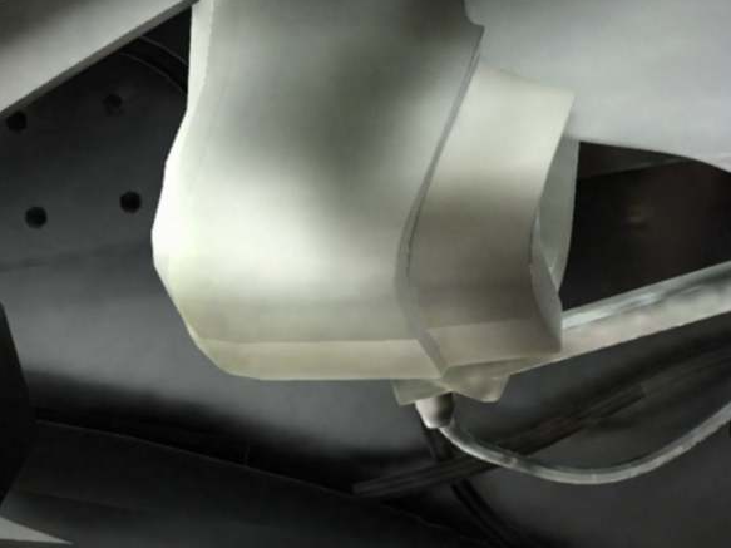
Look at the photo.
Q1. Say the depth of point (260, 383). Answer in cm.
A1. 20.3 centimetres

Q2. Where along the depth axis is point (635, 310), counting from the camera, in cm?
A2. 12.1 centimetres

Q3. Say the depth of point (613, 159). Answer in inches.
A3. 7.4 inches

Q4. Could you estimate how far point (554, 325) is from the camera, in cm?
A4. 10.8 centimetres

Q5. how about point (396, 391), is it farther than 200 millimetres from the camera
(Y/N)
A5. N

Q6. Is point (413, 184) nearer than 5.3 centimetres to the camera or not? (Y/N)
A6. N

